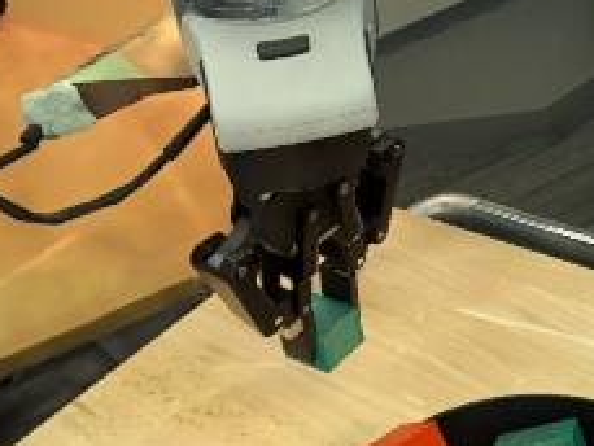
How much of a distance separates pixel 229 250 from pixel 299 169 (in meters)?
0.055

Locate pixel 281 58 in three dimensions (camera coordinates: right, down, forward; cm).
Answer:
(-0.6, -6.4, 44.0)

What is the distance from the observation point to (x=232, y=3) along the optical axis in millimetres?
448

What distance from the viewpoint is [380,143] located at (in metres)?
0.582

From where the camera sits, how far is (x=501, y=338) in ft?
2.225

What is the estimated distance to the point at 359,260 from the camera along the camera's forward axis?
23.39 inches

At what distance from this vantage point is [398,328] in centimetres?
70.8

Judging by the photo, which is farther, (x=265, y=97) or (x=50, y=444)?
(x=50, y=444)

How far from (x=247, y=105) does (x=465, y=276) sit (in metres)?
0.345

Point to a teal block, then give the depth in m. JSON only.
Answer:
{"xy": [338, 315], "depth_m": 0.606}

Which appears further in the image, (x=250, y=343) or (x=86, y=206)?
(x=250, y=343)

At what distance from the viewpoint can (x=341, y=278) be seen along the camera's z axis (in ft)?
1.979

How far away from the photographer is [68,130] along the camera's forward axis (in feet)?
1.677

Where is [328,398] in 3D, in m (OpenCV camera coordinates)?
(0.019, 0.105, 0.668)

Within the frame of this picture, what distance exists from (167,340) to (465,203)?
0.828ft

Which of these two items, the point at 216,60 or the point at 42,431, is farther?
the point at 42,431

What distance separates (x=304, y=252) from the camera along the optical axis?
54.7 centimetres

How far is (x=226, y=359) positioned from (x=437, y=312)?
0.453 feet
